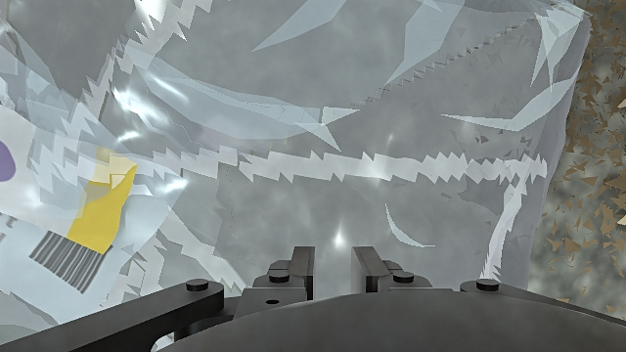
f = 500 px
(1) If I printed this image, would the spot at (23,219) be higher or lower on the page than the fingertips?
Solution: higher
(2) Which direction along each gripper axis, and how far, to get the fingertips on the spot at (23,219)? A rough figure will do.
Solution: 11 centimetres left, 2 centimetres up and 3 centimetres forward
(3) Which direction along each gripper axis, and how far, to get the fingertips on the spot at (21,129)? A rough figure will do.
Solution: 11 centimetres left, 5 centimetres up and 3 centimetres forward
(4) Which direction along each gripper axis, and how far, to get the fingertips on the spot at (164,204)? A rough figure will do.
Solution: 6 centimetres left, 2 centimetres up and 3 centimetres forward
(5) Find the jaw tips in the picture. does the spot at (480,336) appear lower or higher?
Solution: lower
